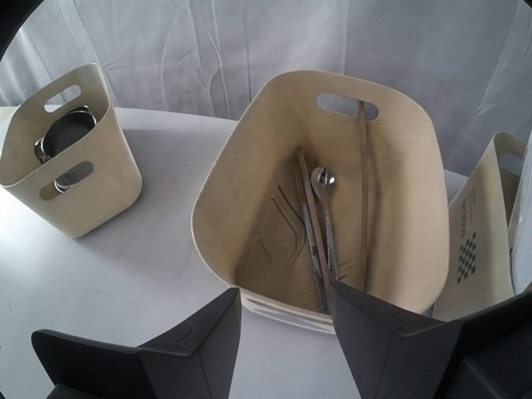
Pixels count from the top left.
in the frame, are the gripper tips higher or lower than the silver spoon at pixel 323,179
lower
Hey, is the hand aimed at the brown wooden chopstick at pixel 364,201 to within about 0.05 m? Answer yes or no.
no
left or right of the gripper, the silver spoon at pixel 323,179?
right
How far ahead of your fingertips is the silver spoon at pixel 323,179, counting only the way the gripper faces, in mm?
258 mm
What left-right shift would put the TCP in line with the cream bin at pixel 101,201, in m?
0.218 m to the left
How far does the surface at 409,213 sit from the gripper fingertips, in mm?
186 mm
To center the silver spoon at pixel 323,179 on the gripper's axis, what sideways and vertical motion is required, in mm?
73 mm to the right and 26 mm up
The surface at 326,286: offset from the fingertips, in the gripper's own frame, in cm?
5.7 cm to the right, 7.7 cm down and 14.9 cm forward
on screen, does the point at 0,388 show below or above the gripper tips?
below
